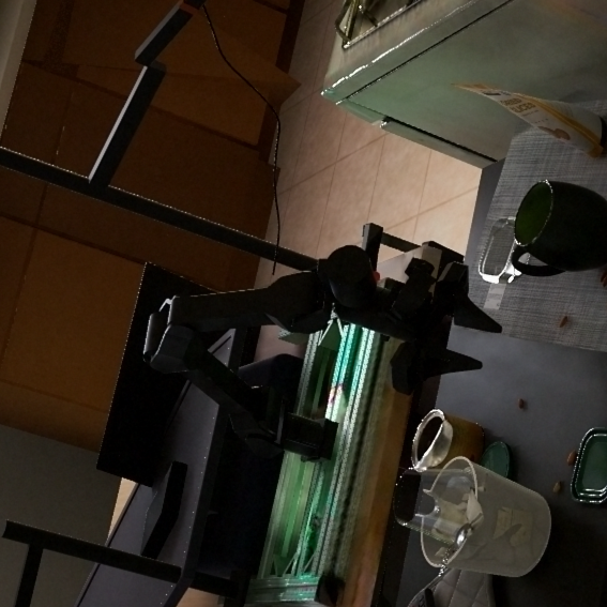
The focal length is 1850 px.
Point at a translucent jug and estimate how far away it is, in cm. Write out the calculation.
Location: (507, 506)
Endpoints: (486, 572), (500, 475)
Span in pixels = √((500 − 486)² + (572 − 475)²) = 98 px
Actual span ≈ 11.7 cm
Depth = focal length × actual span ÷ span in pixels = 1850 × 11.7 ÷ 98 = 220.9 cm
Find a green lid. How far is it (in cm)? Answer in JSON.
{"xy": [596, 459], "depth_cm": 217.2}
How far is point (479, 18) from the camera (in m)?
2.50
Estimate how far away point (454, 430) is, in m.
2.41
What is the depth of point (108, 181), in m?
2.91
